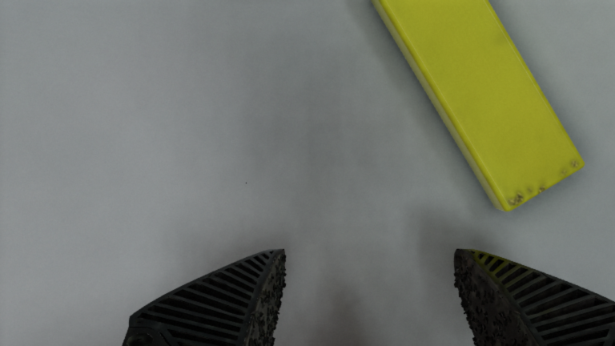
Quick one: depth of the long yellow block at pixel (508, 150)? Report lengths in inches. Around 9.1 in
whats closer to the camera the spot at pixel (119, 29) or the spot at pixel (544, 312) The spot at pixel (544, 312)
How far is the spot at pixel (405, 131) to the long yellow block at pixel (508, 150)? Report lengths in inches. Around 1.4 in
Straight-line distance, the spot at pixel (211, 291) to the spot at pixel (399, 295)? Report lengths in inches. Around 4.0 in
